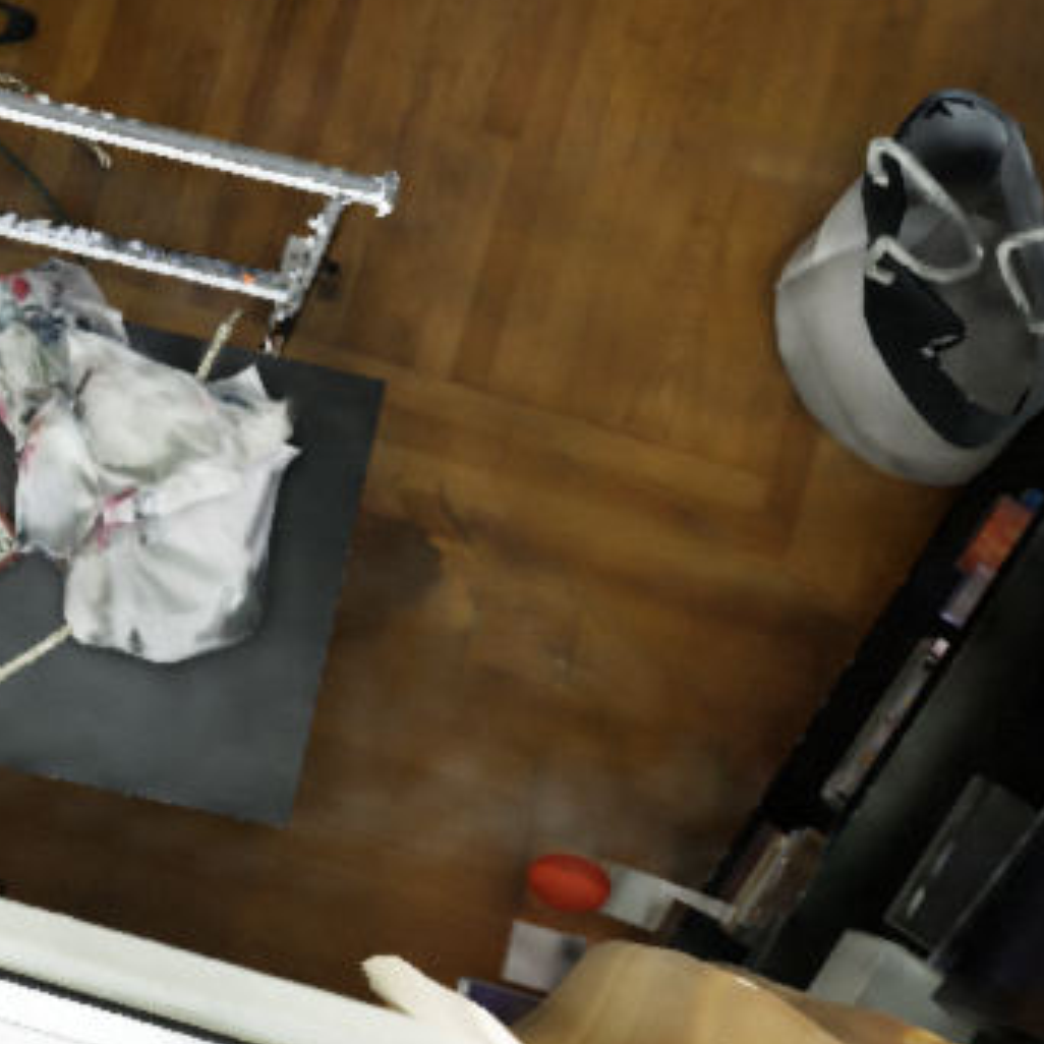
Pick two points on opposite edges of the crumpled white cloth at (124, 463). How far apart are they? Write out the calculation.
Real span ≈ 32.2 cm
Edge pixels: (12, 436), (274, 500)
Span in pixels = √((274 - 12)² + (500 - 436)²) = 270 px
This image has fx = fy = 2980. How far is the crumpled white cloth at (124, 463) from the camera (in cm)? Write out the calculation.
Distance = focal length · real span / span in pixels = 2980 · 32.2 / 270 = 355.4 cm
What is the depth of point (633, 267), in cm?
412.5
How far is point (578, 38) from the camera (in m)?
4.14
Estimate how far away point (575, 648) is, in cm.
408.2
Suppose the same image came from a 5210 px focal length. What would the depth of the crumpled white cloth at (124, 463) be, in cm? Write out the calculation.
Distance = focal length · real span / span in pixels = 5210 · 32.2 / 270 = 621.3 cm
